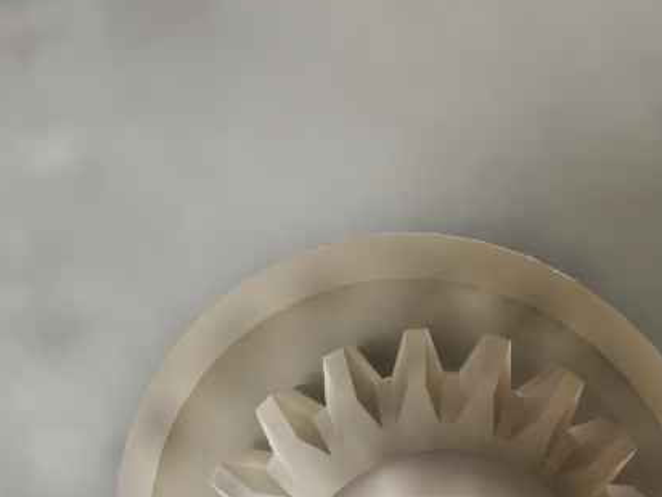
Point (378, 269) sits 0.12 meters from the camera.
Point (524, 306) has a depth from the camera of 0.11 meters.
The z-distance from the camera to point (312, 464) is 0.10 meters.
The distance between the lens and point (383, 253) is 0.12 meters.
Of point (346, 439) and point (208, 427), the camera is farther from point (208, 427).
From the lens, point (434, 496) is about 0.09 meters away.
